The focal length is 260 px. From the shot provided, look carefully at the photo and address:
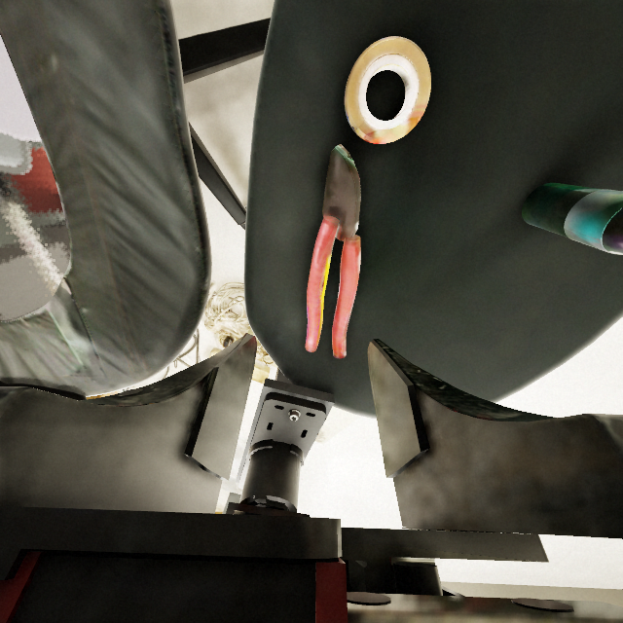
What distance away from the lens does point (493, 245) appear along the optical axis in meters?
0.218

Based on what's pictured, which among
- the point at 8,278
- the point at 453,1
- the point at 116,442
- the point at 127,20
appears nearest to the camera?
the point at 116,442

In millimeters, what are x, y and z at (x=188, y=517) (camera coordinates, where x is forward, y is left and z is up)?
(25, 12, -20)

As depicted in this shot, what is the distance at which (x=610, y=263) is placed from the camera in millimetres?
217

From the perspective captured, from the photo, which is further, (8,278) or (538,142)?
(8,278)

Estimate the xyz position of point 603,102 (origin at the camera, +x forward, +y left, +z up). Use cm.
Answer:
(16.7, -18.5, 13.3)

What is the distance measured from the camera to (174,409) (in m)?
0.069

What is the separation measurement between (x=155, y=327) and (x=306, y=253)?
0.459 ft

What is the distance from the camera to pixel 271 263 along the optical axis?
0.735 feet

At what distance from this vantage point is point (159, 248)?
0.184 metres

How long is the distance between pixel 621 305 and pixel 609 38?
0.202 m

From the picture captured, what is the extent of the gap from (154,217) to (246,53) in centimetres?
37.7

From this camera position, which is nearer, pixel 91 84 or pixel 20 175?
pixel 91 84

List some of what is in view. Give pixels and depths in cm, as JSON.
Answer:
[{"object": "beige tape roll", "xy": [375, 61], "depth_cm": 15.2}, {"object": "small dark bottle", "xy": [587, 206], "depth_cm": 15.2}]

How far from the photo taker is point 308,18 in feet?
0.499

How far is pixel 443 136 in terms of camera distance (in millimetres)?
182

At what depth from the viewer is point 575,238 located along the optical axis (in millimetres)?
163

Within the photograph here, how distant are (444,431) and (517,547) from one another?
0.096ft
